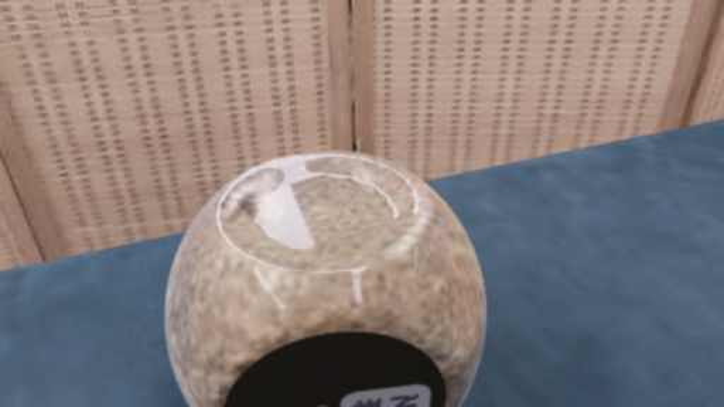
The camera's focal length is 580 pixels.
[INFO] 3D dist the surface at <304, 118> to the surface at <549, 62>: 14.2 inches
[INFO] the surface at <388, 151> camera depth: 35.4 inches
[INFO] depth to the surface at <304, 118>: 33.7 inches
[INFO] the surface at <526, 84> depth from viewpoint: 33.0 inches
[INFO] distance between the surface at <388, 151> and the surface at <211, 236>: 30.0 inches
